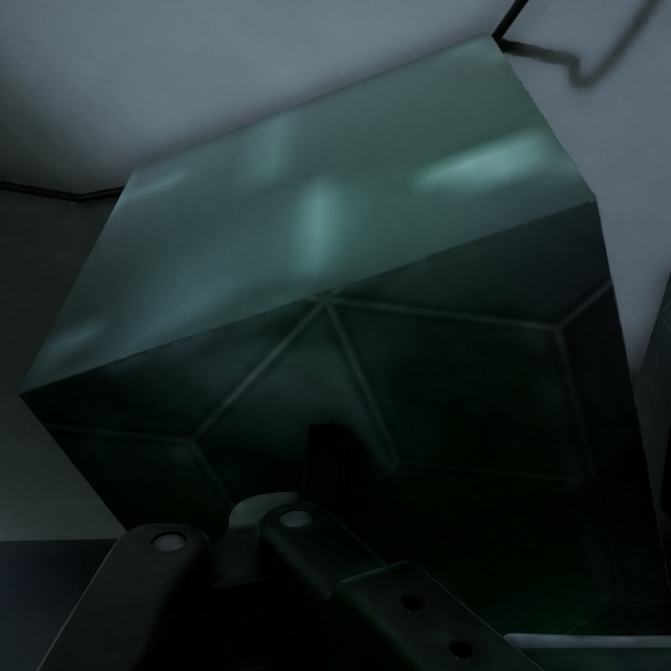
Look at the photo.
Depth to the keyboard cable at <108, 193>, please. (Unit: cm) 24.1 centimeters
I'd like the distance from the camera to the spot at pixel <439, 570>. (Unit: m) 0.182 meters
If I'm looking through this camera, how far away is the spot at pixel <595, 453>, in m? 0.161 meters
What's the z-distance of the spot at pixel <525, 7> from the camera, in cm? 21.8 centimeters
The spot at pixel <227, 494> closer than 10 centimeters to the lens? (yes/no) No
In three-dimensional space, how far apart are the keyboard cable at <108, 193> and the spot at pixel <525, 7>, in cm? 13.6 centimeters
